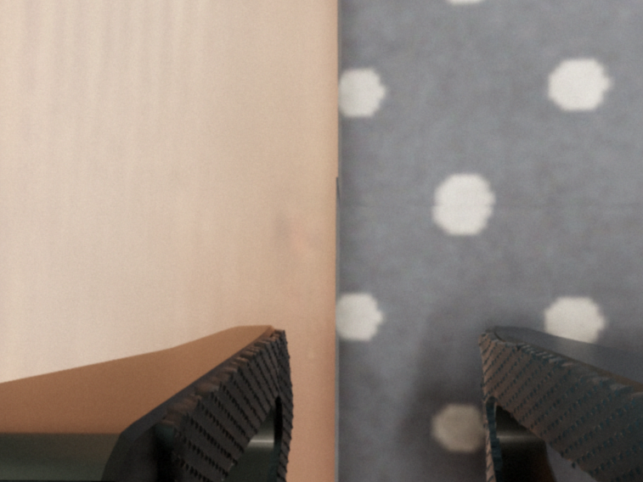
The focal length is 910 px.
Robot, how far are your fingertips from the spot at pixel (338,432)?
31mm.
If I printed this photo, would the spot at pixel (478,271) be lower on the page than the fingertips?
No.
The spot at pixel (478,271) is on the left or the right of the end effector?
Right.
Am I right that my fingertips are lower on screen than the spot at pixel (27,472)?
No.
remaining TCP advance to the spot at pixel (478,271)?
24mm.
